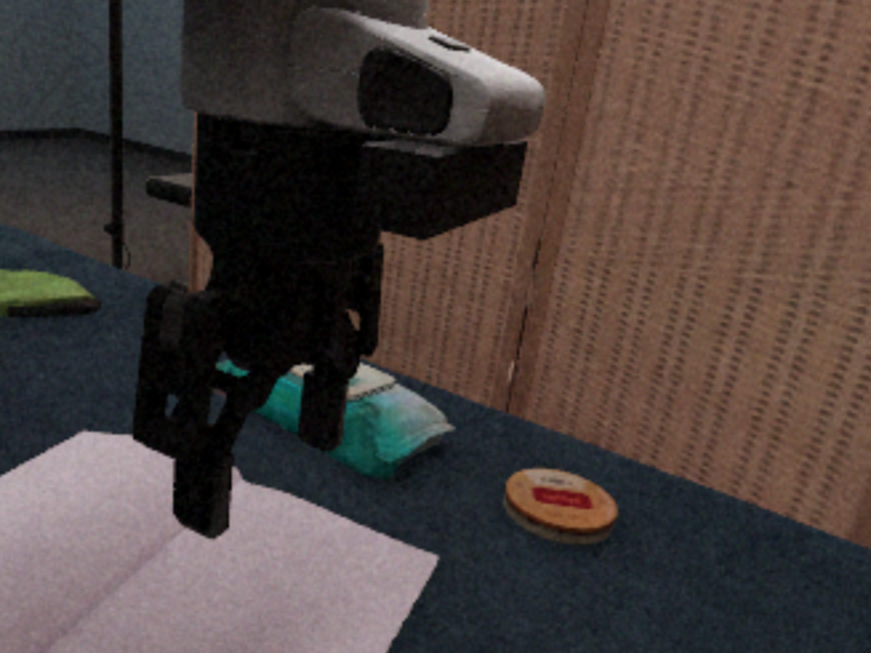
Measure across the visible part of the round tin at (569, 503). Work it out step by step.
True size ≈ 7.8 cm
Edges: (506, 482), (614, 519)
Size in the image = √((614 − 506)² + (519 − 482)²) = 114 px
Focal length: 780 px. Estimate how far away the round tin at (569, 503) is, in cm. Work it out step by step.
Distance from the camera = focal length × true size ÷ size in the image = 780 × 7.8 ÷ 114 = 53.4 cm
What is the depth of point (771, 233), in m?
0.909
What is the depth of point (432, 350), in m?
1.328
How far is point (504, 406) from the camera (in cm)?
122.4
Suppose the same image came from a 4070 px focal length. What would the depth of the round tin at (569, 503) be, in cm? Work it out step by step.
Distance from the camera = focal length × true size ÷ size in the image = 4070 × 7.8 ÷ 114 = 278.5 cm
